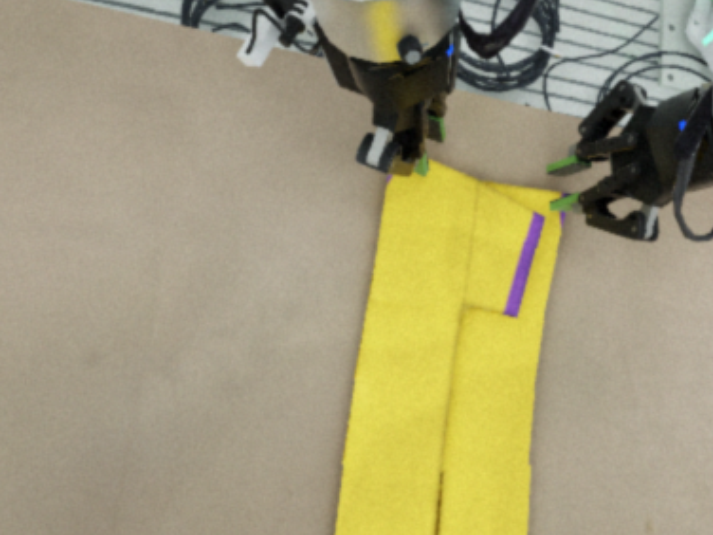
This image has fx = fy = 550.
Q1. Could you estimate how far point 256,332 is from the camera? [m] Round it.
A1. roughly 0.50 m

Q2. Could you estimate how far point 590,143 is from the camera? [m] Round it.
A2. roughly 0.46 m

Q3. Could you estimate how far point 181,450 is from the camera? [m] Round it.
A3. roughly 0.48 m

Q4. Could you estimate how far point 287,84 is from the camera? [m] Round it.
A4. roughly 0.53 m

Q5. Could you estimate how far point 512,239 is from the camera? [m] Round it.
A5. roughly 0.52 m

Q6. Could you estimate how far point 194,503 is from the camera? [m] Round it.
A6. roughly 0.48 m

